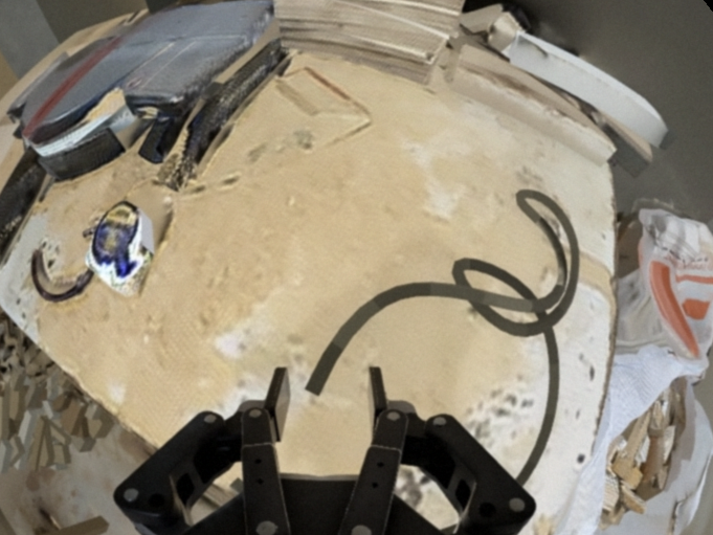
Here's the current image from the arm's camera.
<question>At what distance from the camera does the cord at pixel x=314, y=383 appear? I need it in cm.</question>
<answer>17.6cm</answer>
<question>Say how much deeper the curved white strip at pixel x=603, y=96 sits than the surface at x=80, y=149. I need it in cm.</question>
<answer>4.4cm</answer>
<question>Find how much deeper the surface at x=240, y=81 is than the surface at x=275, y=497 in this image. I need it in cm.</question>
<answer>18.6cm</answer>
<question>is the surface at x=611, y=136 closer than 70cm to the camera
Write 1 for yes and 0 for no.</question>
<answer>1</answer>
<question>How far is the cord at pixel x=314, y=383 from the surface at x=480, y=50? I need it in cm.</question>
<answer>39.9cm</answer>
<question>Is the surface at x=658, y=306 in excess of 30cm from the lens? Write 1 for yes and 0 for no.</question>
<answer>1</answer>
